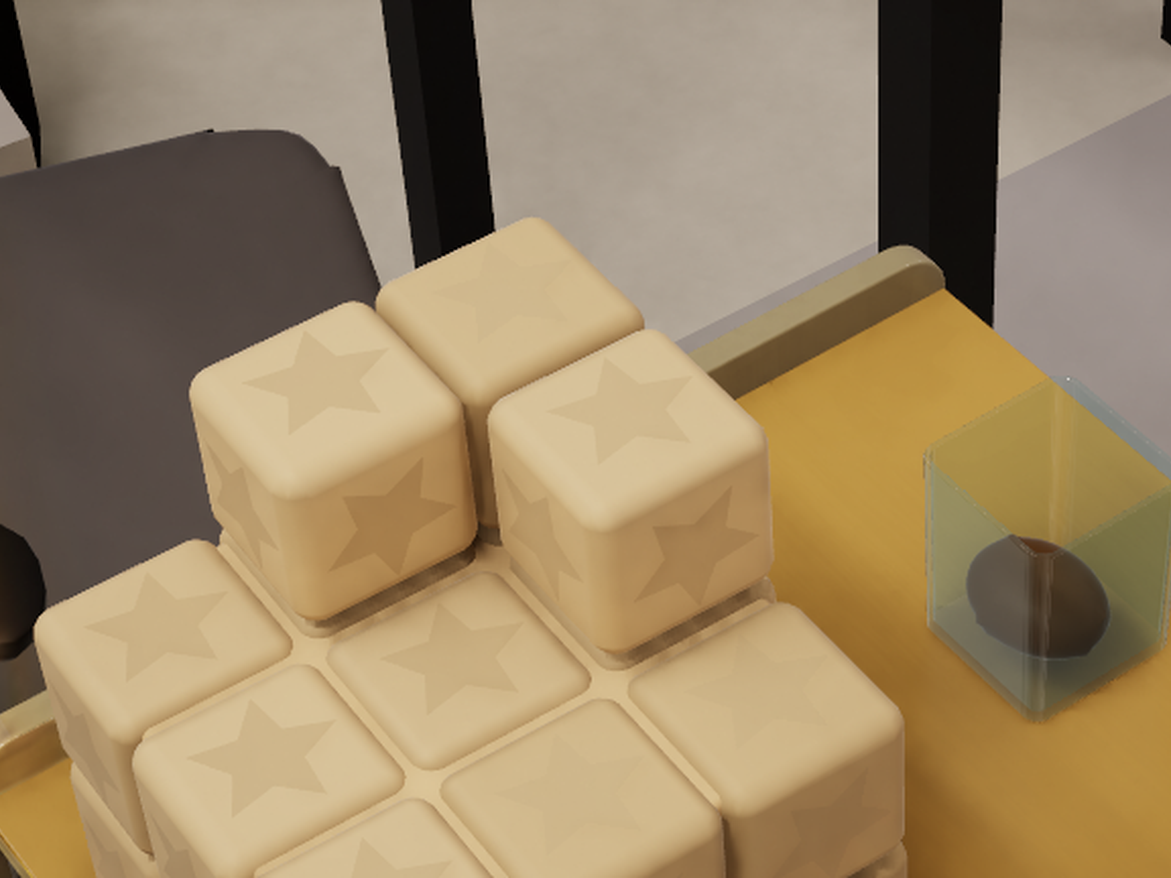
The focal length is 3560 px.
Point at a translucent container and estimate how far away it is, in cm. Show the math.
Pixel: (1104, 505)
Edges: (977, 418), (1129, 670)
Span in pixels = √((1129 - 977)² + (670 - 418)²) = 294 px
Real span ≈ 9.5 cm
Distance = focal length × real span / span in pixels = 3560 × 9.5 / 294 = 115.0 cm
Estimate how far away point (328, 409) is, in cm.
96.5
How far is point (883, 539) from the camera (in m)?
1.17
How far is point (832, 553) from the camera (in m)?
1.16
